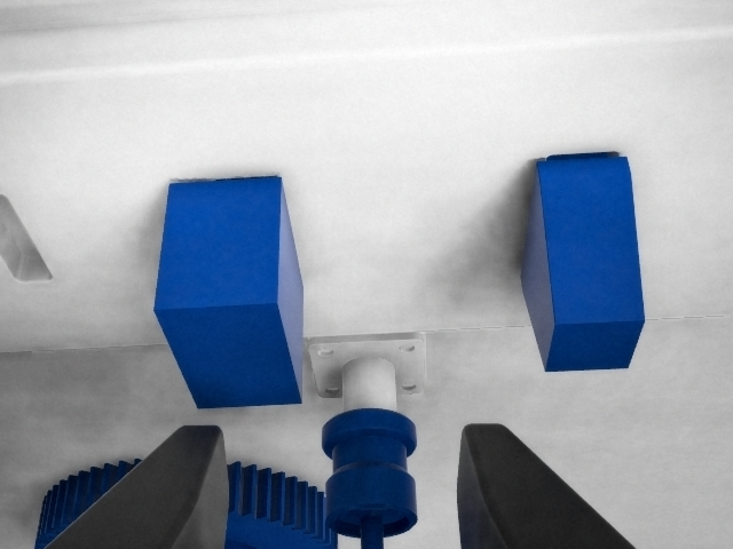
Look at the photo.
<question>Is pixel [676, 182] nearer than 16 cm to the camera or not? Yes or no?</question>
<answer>Yes</answer>
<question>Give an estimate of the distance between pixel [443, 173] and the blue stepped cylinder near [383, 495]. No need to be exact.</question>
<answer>It's about 5 cm.</answer>
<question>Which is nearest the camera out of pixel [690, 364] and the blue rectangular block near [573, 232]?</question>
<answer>That would be the blue rectangular block near [573, 232].</answer>
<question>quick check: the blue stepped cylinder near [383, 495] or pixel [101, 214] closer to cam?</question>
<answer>Pixel [101, 214] is the nearer one.</answer>
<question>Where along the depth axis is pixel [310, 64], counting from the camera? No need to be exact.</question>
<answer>I'd estimate 9 cm.</answer>
